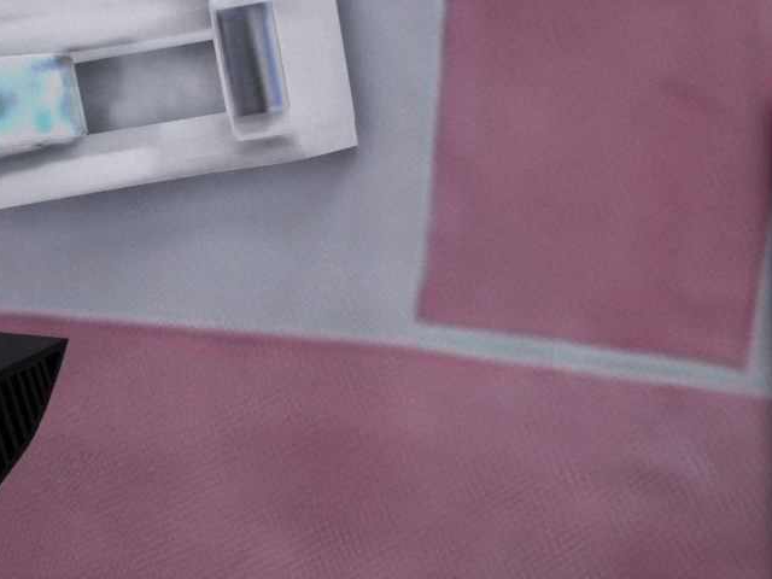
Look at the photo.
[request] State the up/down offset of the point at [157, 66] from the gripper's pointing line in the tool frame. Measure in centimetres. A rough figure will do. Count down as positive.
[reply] -2
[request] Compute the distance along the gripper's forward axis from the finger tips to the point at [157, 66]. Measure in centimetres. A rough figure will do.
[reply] 8
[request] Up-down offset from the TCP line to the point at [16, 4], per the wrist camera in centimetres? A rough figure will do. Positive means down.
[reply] -3
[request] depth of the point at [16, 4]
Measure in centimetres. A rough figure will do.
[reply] 22
